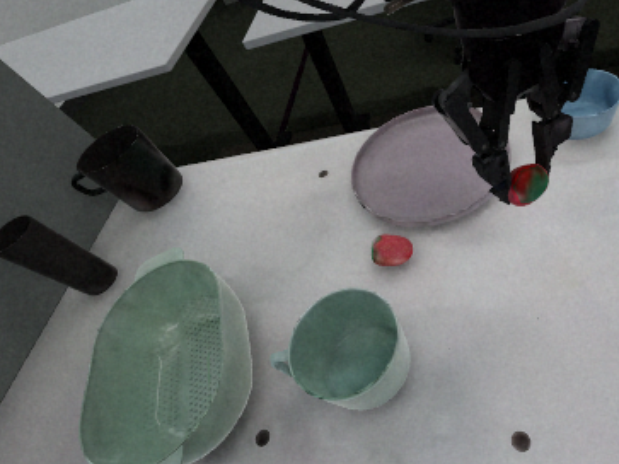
what depth is the green cup near (362, 369) at
[A] 41.8 cm
[B] 68.6 cm
[C] 112.5 cm
[A]
Depth estimate for the strawberry near (524, 186), please.
[A] 29.9 cm
[B] 119.2 cm
[C] 59.7 cm
[D] 15.0 cm
[A]
How far into the scene is the green colander basket near (191, 376), counting from the camera?
[A] 106.7 cm
[B] 423.0 cm
[C] 212.5 cm
[D] 53.6 cm
[D]
What depth would a depth sensor at the camera report for the spot at pixel (329, 82)?
[A] 46.6 cm
[B] 161.0 cm
[C] 299.4 cm
[D] 86.6 cm
[B]
